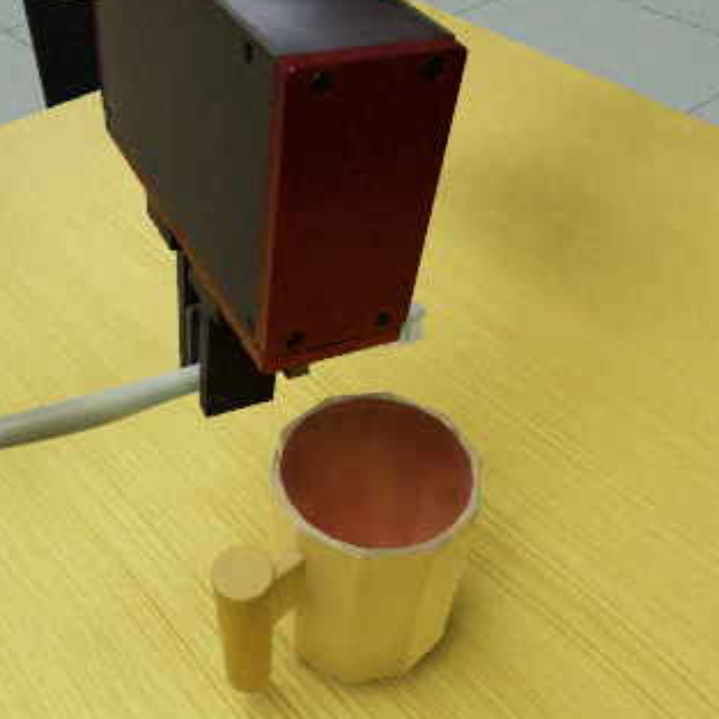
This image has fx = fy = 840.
[request] Exceeds 2.4 inches in width: the beige cup at x=373, y=529?
[reply] Yes
[request] Which object, the light green toothbrush or the beige cup at x=373, y=529, has more distance to the camera?
[reply] The beige cup
[request] Longest side of the beige cup at x=373, y=529 — how long?
[reply] 4.8 inches
